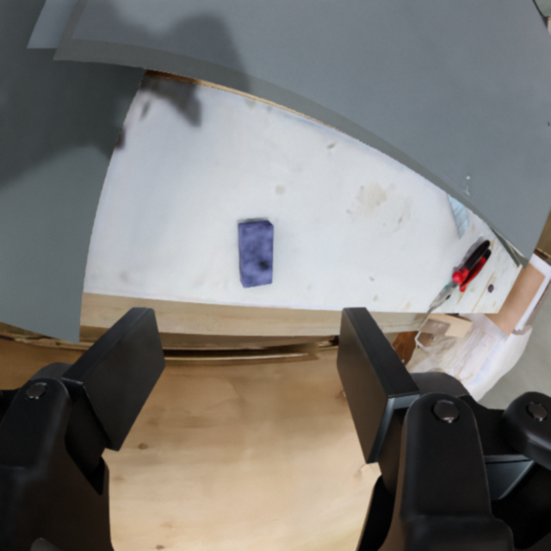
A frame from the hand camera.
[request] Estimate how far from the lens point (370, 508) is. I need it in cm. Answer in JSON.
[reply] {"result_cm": 3.6}
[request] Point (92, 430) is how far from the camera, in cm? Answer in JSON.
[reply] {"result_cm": 4.2}
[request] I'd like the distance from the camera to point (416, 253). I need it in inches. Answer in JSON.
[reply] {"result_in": 13.7}
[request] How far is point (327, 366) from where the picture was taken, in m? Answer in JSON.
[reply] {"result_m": 1.420}
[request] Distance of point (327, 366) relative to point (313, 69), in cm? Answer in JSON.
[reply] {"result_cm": 146.3}
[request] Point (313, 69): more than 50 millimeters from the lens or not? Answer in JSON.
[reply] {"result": true}
